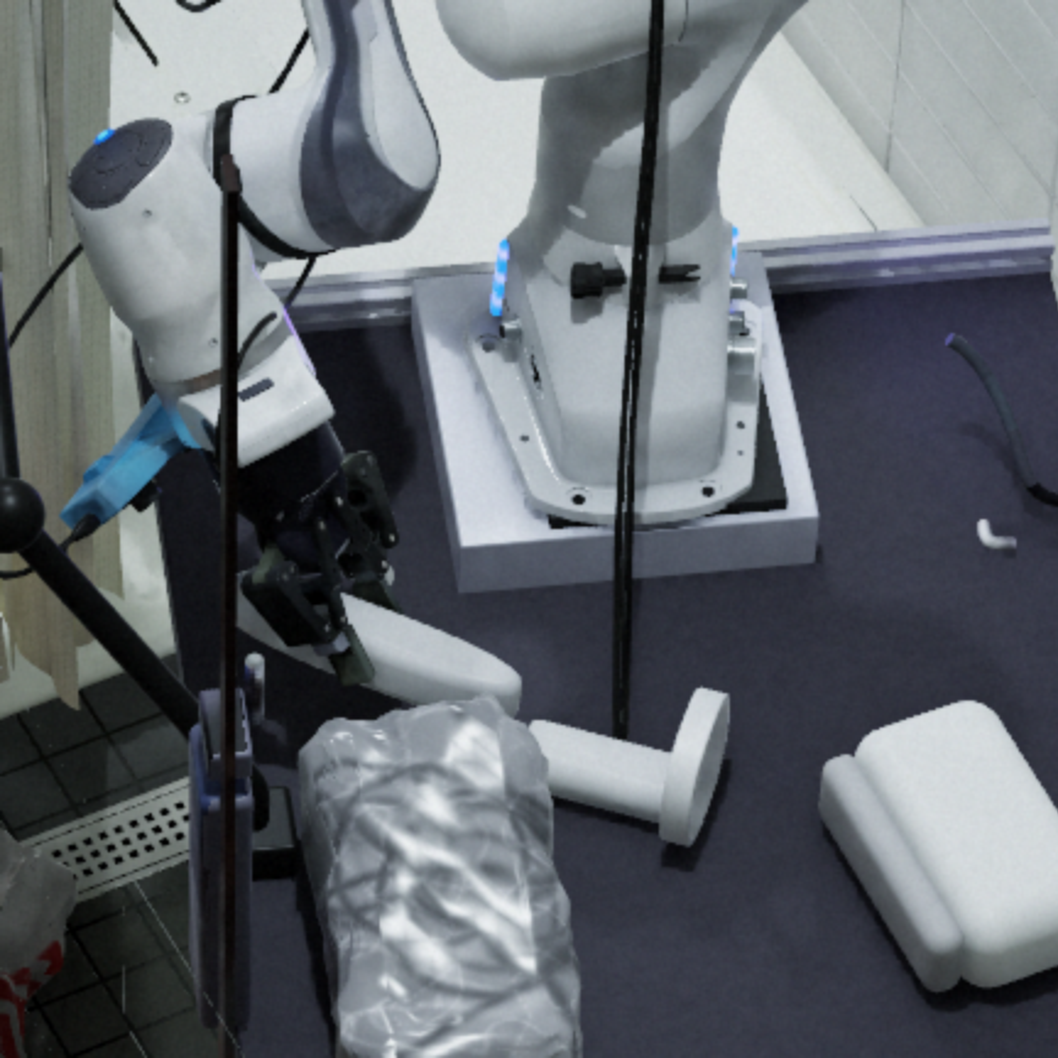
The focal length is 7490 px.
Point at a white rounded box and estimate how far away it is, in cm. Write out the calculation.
Position in the image: (931, 787)
Edges: (886, 726), (1035, 971)
Size in pixels = √((1035 - 886)² + (971 - 726)²) = 287 px
Real size ≈ 17.5 cm
Distance = focal length · real size / size in pixels = 7490 · 17.5 / 287 = 456.7 cm
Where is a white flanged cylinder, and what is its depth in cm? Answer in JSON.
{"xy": [701, 743], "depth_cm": 437.6}
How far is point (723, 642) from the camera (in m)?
4.539
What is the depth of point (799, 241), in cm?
472.3
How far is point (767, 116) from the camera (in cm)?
603.8
